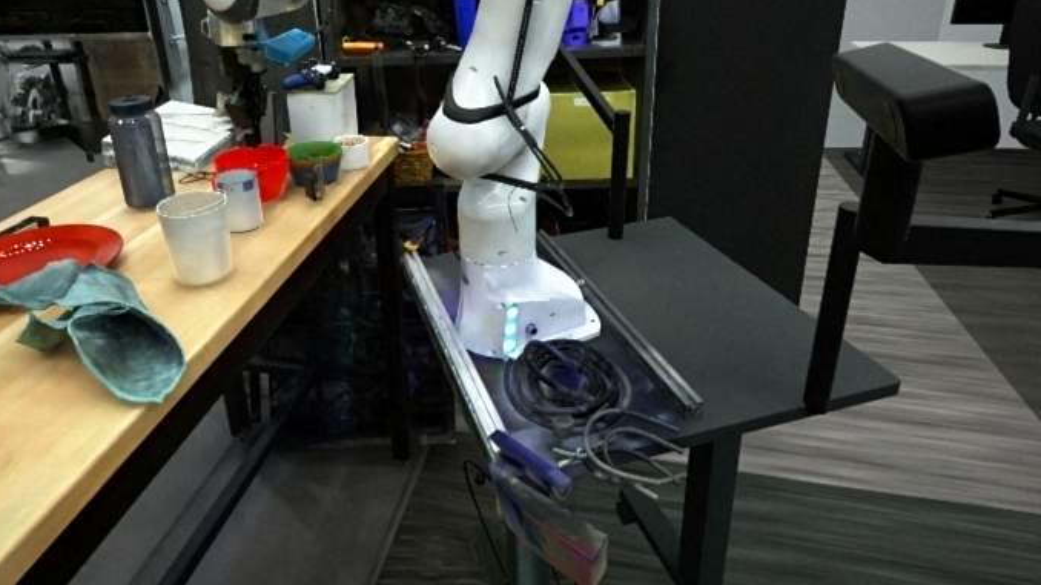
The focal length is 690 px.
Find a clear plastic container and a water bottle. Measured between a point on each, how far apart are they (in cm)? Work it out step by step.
Clear plastic container: pixel (188, 198), depth ≈ 104.3 cm
Water bottle: pixel (135, 158), depth ≈ 125.2 cm
Gap across the image ≈ 18.9 cm
Depth gap = 125.2 - 104.3 = 20.9 cm
Straight-line distance = √(gap across the image² + depth gap²) = √(18.9² + 20.9²) = 28.2 cm
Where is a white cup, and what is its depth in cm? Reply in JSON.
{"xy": [194, 243], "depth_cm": 97.9}
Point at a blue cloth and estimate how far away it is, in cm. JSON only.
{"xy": [140, 355], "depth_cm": 84.1}
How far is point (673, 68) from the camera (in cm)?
188.7
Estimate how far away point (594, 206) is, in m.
2.515
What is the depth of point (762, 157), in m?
1.860
